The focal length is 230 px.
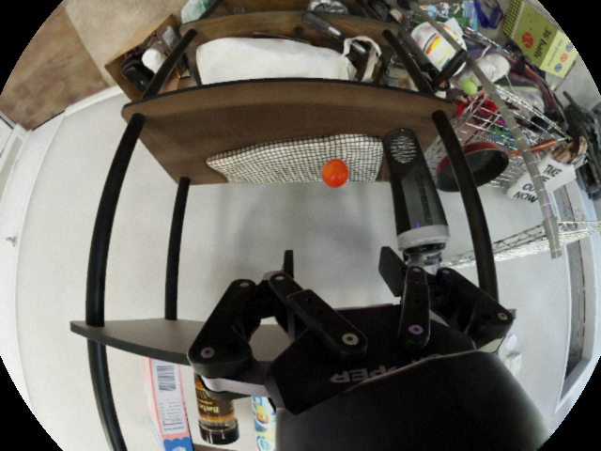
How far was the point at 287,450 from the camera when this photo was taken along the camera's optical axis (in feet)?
0.11

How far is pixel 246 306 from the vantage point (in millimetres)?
109

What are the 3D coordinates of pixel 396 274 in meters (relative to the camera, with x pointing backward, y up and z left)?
(-0.132, -0.031, -0.061)

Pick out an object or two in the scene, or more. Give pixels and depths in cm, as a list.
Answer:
- black shaker bottle [420, 186]: 31.8 cm

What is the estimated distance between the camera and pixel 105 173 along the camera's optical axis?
0.64 metres

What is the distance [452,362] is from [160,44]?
3.397 ft

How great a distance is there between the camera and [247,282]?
0.11 m

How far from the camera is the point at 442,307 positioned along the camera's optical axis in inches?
4.47

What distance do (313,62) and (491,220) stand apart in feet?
2.77

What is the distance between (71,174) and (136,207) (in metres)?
0.53

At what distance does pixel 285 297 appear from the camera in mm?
100

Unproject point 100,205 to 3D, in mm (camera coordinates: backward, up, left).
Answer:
(-226, 28, 277)

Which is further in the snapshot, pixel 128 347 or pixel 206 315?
pixel 206 315

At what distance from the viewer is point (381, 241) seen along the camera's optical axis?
2.033ft

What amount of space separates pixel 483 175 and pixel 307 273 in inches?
25.76

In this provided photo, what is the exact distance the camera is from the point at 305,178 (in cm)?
52.4

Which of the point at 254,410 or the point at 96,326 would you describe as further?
the point at 254,410

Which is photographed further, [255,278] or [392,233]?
[392,233]
